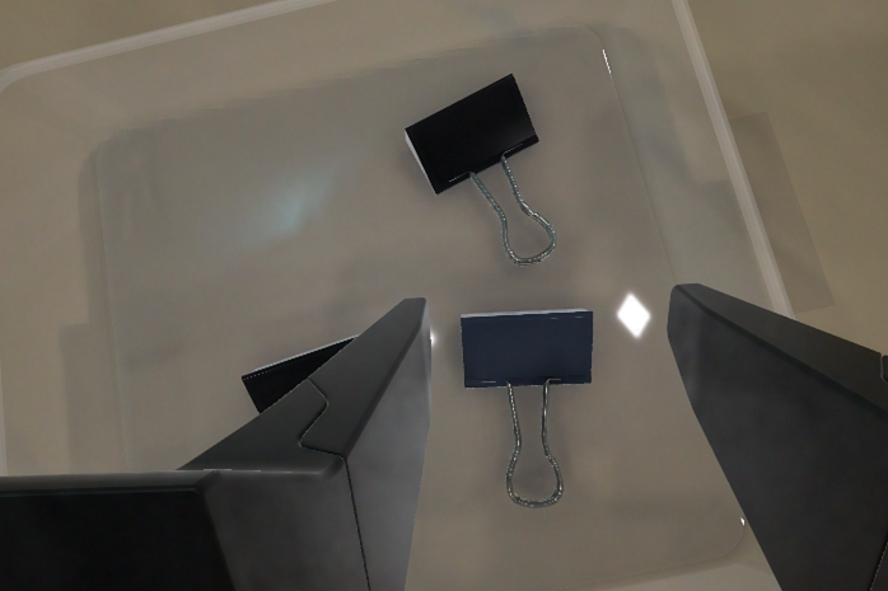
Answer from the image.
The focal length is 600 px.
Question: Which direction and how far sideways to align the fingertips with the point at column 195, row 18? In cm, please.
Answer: 10 cm to the left

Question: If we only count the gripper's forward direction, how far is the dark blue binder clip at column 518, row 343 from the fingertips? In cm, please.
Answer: 3 cm

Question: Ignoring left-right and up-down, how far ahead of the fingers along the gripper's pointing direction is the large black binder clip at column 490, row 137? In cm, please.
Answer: 7 cm

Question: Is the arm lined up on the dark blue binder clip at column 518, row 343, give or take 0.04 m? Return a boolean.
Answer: true

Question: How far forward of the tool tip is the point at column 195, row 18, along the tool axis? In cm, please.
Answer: 11 cm

